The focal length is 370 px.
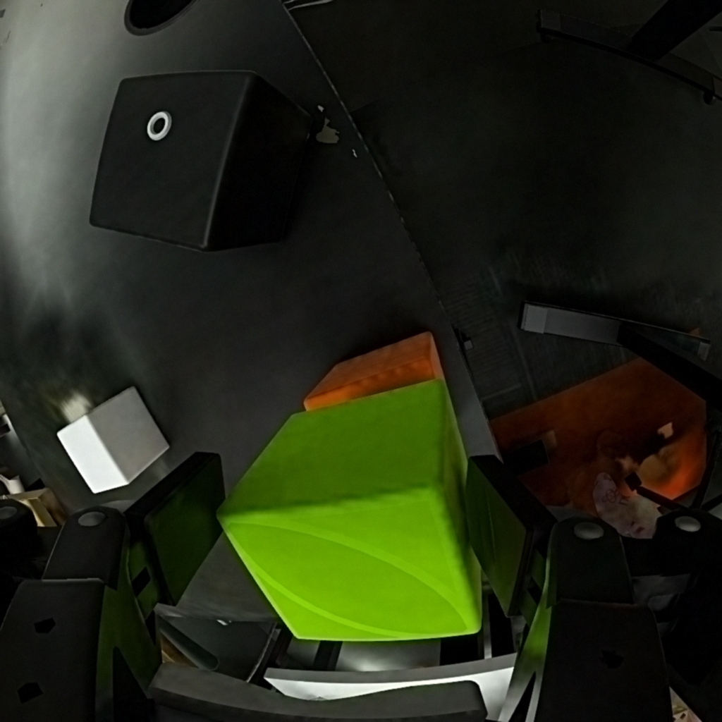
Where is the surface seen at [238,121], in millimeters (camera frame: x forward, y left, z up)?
(111, 44, 87)

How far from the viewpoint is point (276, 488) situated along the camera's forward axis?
8.3cm

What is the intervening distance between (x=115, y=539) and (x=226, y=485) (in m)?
0.23

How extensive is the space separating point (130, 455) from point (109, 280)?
12.4 centimetres

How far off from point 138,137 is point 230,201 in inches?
2.16

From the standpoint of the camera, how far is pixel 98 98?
0.594ft

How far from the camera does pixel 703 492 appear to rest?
0.79 metres

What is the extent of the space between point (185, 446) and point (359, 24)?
109.2 centimetres

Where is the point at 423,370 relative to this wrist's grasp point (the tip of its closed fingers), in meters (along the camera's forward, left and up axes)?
(0.040, -0.028, 0.030)

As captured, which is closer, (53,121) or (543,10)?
(53,121)

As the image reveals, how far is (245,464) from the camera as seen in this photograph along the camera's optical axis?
0.794ft

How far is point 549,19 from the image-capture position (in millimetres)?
543

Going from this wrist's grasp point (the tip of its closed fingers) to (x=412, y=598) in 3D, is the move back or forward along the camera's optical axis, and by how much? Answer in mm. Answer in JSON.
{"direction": "back", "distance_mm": 24}

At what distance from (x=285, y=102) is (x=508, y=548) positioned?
0.576 ft

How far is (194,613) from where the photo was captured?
0.33 meters

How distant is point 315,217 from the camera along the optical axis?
0.18 meters

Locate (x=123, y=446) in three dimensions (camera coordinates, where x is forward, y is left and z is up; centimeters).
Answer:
(20.9, 15.8, -5.7)

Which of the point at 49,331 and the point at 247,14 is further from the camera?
the point at 49,331

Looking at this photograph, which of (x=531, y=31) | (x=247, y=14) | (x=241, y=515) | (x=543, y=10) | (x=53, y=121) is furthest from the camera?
(x=531, y=31)

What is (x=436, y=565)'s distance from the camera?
0.230 ft

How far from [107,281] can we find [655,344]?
84.9 centimetres

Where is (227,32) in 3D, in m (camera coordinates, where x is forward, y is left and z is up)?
(0.157, 0.083, 0.205)

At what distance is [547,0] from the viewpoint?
1.934ft

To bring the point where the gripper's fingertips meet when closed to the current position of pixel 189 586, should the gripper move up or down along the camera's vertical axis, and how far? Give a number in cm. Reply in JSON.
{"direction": "down", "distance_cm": 20.3}

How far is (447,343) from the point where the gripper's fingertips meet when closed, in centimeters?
11.5

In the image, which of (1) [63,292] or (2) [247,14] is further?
(1) [63,292]

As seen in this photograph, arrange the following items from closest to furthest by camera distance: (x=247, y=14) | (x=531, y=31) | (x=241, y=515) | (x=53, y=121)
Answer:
1. (x=241, y=515)
2. (x=247, y=14)
3. (x=53, y=121)
4. (x=531, y=31)
